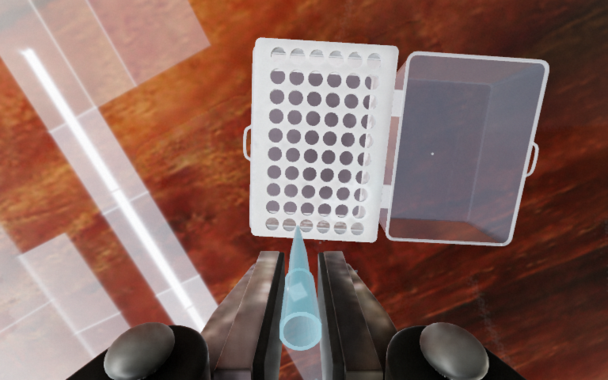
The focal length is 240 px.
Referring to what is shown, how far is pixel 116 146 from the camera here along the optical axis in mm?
199

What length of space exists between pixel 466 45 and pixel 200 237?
26.1cm

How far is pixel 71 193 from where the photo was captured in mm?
206

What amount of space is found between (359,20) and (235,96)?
10.8 centimetres

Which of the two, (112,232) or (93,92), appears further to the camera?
(112,232)

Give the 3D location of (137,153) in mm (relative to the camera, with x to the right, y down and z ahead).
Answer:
(-136, -30, 199)

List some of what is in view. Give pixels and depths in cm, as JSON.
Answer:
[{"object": "white pipette tip holder", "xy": [400, 161], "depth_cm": 19.6}]

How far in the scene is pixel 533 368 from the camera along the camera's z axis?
0.232 m

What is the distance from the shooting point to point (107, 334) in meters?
0.229

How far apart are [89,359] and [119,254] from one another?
0.116 m

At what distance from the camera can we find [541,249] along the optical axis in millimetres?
212

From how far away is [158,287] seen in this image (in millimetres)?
221

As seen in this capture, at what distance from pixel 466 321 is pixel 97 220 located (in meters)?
0.340

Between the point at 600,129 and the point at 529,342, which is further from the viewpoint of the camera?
the point at 529,342

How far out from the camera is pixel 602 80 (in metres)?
0.188

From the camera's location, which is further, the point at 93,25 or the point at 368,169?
the point at 93,25

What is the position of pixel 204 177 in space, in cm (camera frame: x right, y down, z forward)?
(-8.2, -1.0, 20.3)

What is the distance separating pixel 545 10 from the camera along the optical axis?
0.180m
